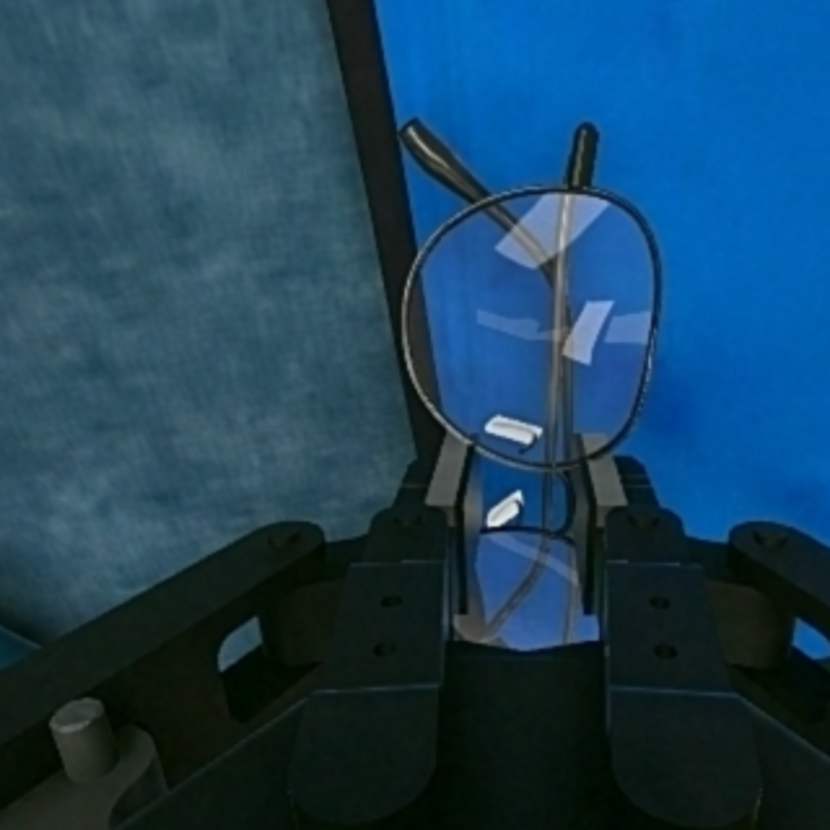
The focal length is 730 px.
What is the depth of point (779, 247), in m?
0.175
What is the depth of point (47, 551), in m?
0.199
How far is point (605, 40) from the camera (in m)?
0.144
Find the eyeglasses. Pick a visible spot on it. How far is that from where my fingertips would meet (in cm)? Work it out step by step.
Where the fingertips would meet: pixel (526, 488), depth ≈ 15.3 cm
Eyeglasses: pixel (512, 296), depth ≈ 13.0 cm
Ahead = object depth - fingertip depth = 13.0 - 15.3 = -2.3 cm
Right of the fingertips ≈ -0.3 cm
Down from the fingertips ≈ -3.4 cm
Straight-line distance = √(ahead² + right² + down²) = √((-2.3)² + (-0.3)² + (-3.4)²) = 4.1 cm
